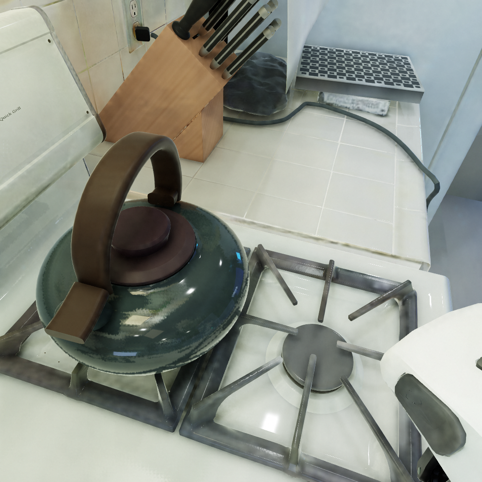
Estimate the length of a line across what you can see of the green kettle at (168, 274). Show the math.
Actual size ≈ 17.3 cm
Endpoints: (73, 222), (240, 313)
Size in pixels = √((240 - 73)² + (313 - 222)²) = 190 px
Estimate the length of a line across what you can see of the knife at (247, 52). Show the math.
Actual size ≈ 10.3 cm
Endpoints: (222, 78), (273, 27)
Size in pixels = √((273 - 222)² + (78 - 27)²) = 72 px
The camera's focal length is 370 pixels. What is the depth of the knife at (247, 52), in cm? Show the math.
Depth = focal length · actual size / size in pixels = 370 · 10.3 / 72 = 52.9 cm
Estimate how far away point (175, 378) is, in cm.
41.4
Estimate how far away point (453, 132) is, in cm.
109.1
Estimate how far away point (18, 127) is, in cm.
40.5
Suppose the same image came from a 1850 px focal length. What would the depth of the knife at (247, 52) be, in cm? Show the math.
Depth = focal length · actual size / size in pixels = 1850 · 10.3 / 72 = 264.7 cm
